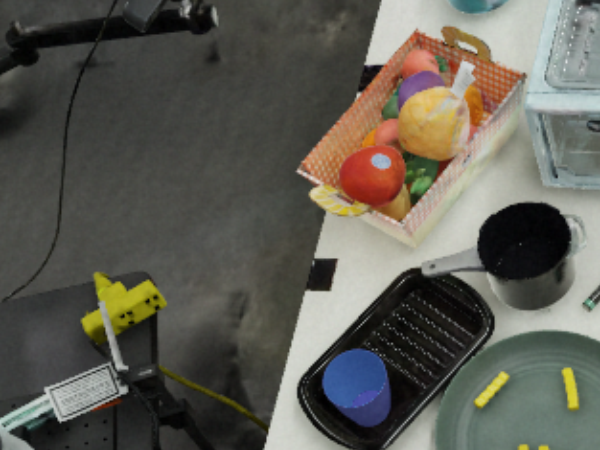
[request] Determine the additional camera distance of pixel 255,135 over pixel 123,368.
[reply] 1.27 m
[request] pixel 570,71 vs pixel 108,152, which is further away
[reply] Pixel 108,152
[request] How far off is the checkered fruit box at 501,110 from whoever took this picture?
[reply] 1.83 m
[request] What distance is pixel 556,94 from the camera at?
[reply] 1.68 m
